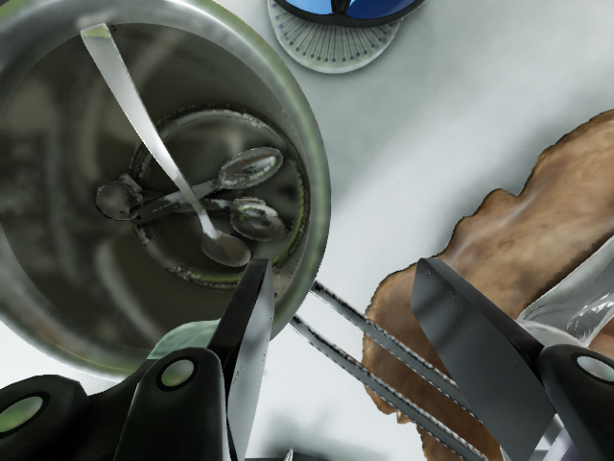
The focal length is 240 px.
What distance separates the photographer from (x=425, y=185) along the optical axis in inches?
7.85

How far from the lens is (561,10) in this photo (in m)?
0.178

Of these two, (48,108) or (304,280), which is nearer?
(304,280)

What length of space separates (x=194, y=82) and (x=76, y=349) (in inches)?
6.49

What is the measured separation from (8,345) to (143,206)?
21.6cm

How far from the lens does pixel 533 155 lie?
0.193 m

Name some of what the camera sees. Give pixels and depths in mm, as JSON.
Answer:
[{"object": "measuring spoons", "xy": [251, 171], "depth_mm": 197}, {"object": "round patterned disc", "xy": [330, 52], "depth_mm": 179}, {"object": "metal spoon", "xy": [99, 37], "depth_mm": 104}]

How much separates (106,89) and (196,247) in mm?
121

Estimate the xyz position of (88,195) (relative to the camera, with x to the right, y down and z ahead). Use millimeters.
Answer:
(-151, -24, 165)

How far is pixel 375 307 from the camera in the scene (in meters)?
0.168

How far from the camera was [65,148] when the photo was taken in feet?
0.470

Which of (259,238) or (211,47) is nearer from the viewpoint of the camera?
(211,47)

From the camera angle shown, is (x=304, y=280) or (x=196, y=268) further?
(x=196, y=268)

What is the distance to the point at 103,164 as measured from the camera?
0.171 metres

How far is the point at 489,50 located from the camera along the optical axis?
184 mm

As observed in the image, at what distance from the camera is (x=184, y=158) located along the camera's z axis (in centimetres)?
19.9

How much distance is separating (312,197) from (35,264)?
6.05 inches

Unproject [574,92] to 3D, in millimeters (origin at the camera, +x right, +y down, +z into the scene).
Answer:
(209, -108, 186)
